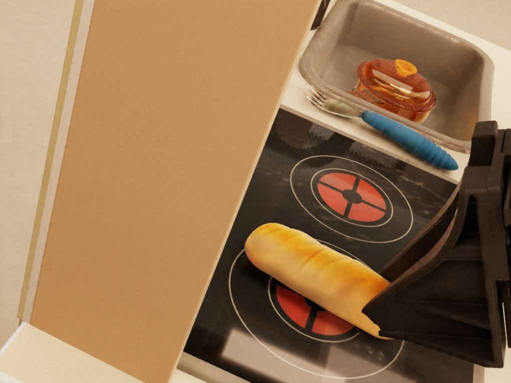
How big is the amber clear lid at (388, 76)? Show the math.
Actual span ≈ 8.4 cm
Endpoints: (361, 63), (434, 99)
Span in pixels = √((434 − 361)² + (99 − 63)²) = 81 px
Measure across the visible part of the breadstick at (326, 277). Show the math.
Actual span ≈ 3.0 cm
Endpoints: (313, 301), (340, 253)
Span in pixels = √((340 − 313)² + (301 − 253)²) = 55 px
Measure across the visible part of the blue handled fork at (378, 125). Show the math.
Actual span ≈ 13.2 cm
Endpoints: (309, 91), (457, 164)
Span in pixels = √((457 − 309)² + (164 − 91)²) = 165 px
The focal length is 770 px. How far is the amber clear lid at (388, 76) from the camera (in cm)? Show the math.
Depth = focal length × actual span ÷ span in pixels = 770 × 8.4 ÷ 81 = 79.9 cm
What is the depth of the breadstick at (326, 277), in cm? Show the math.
Depth = focal length × actual span ÷ span in pixels = 770 × 3.0 ÷ 55 = 42.0 cm
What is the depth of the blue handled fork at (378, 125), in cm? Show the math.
Depth = focal length × actual span ÷ span in pixels = 770 × 13.2 ÷ 165 = 61.6 cm
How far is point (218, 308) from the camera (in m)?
0.412
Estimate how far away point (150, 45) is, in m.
0.270
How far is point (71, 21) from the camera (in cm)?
198.7
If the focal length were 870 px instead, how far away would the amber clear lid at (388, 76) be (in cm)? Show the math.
Depth = focal length × actual span ÷ span in pixels = 870 × 8.4 ÷ 81 = 90.2 cm
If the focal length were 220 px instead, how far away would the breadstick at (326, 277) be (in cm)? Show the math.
Depth = focal length × actual span ÷ span in pixels = 220 × 3.0 ÷ 55 = 12.0 cm
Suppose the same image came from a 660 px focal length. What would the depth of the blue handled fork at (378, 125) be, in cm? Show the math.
Depth = focal length × actual span ÷ span in pixels = 660 × 13.2 ÷ 165 = 52.8 cm
